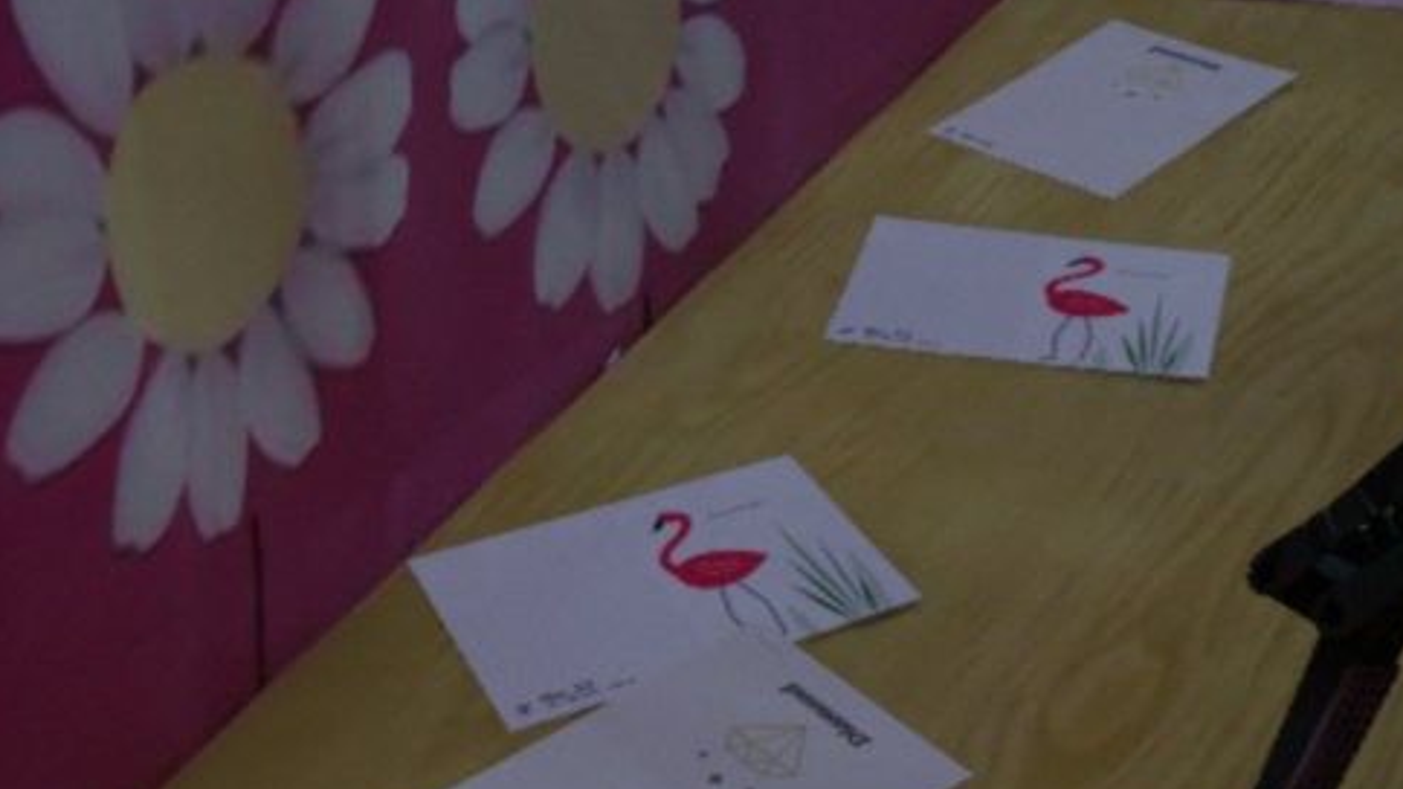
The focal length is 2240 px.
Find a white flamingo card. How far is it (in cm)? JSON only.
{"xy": [572, 645], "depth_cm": 69.4}
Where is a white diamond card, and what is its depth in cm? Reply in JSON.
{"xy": [752, 752], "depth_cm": 65.2}
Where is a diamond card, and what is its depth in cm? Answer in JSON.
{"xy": [1097, 134], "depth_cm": 94.1}
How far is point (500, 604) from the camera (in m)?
0.711
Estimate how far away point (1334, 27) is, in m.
1.013
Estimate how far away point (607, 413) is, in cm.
79.5
